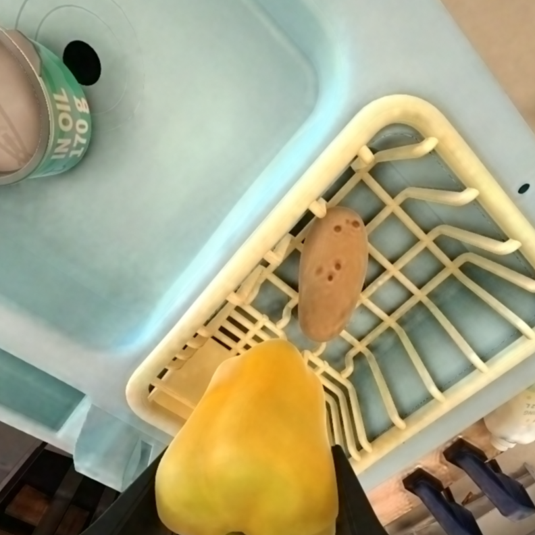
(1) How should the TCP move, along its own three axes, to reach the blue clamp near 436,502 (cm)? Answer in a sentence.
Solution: The end effector reaches the blue clamp near 436,502 with its fingertips after moving 14 cm right, 17 cm down and 18 cm forward.
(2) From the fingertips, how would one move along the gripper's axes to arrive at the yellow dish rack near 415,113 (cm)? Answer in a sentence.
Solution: The arm brings its fingertips to the yellow dish rack near 415,113 by translating the gripper 5 cm right, 11 cm up and 2 cm forward.
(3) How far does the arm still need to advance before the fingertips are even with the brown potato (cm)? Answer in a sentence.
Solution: The forward distance from the fingertips along the gripper's pointing direction to the brown potato is 5 cm.
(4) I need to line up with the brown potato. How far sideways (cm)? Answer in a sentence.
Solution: With respect to the gripper tips, the lateral displacement of the brown potato is 3 cm right.
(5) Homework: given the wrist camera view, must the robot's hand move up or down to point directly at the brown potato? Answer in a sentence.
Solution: For pointing at the brown potato, the required shift in the wrist image is up.
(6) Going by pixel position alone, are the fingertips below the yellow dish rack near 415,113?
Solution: Yes.
